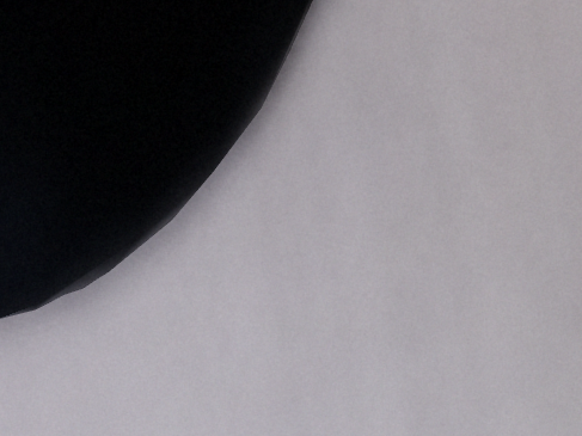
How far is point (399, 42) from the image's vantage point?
0.850 feet

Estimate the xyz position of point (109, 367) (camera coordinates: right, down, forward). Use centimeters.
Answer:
(-2.6, 2.2, 24.5)

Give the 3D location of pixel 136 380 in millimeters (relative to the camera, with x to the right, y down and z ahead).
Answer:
(-22, 23, 245)

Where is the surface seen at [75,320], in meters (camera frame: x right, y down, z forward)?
(-0.031, 0.015, 0.246)

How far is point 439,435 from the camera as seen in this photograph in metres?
0.25

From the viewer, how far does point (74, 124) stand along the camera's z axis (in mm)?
215

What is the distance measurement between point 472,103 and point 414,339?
0.04 m

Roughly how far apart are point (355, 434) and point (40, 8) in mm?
80

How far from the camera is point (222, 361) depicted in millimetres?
248

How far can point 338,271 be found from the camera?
0.25 meters

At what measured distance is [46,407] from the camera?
243 mm

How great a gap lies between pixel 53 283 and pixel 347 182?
5.4 cm

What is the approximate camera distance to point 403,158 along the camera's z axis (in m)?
0.26

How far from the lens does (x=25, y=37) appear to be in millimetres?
210

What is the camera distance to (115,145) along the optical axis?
8.65 inches

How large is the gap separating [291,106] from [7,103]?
0.06 m

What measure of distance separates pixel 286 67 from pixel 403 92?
18 mm
